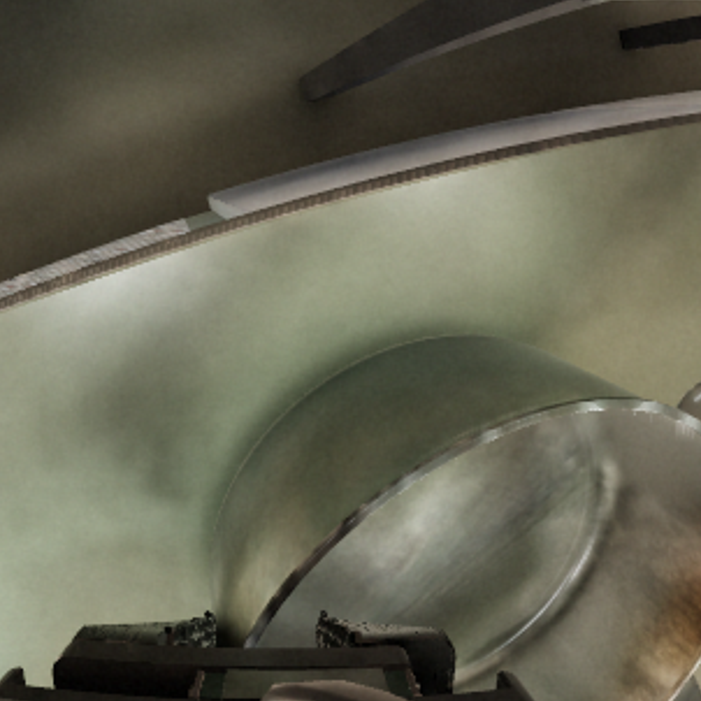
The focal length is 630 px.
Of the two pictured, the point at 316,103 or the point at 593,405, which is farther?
the point at 316,103

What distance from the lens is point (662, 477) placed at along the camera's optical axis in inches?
8.68

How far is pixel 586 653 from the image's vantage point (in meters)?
0.249

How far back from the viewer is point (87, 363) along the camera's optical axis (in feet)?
0.620

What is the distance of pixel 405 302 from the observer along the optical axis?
0.707ft

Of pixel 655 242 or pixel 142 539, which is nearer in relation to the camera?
pixel 142 539

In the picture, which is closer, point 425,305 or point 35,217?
point 425,305

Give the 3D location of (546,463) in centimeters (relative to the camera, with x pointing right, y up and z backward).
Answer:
(8.2, -4.6, -25.1)

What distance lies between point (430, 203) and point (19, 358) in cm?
14.5

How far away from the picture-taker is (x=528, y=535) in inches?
10.23

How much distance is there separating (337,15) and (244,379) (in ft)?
2.969

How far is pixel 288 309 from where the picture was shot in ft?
0.670

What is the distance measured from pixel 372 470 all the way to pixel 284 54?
92.3 cm

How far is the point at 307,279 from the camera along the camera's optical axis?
203 mm

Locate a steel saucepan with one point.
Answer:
[595,523]

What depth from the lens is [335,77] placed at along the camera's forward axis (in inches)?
30.15

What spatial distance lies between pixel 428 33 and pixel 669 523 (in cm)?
43.9

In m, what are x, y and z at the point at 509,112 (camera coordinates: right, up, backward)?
(0.290, 0.425, -1.051)
